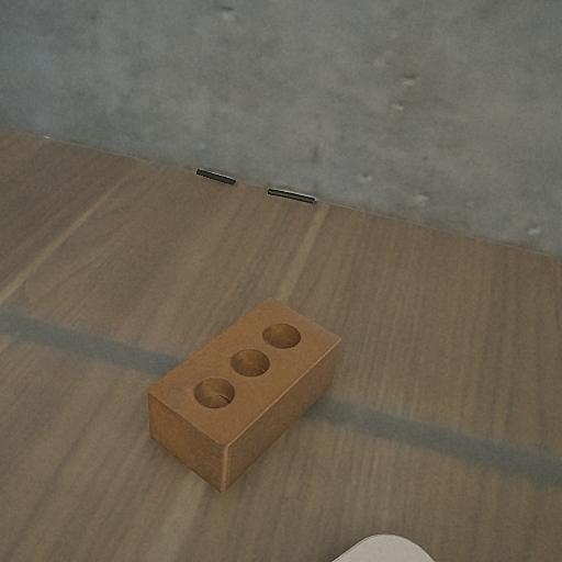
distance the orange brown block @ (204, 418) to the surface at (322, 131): 28 cm.
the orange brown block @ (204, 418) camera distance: 31 cm.
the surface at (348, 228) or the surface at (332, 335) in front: The surface at (332, 335).
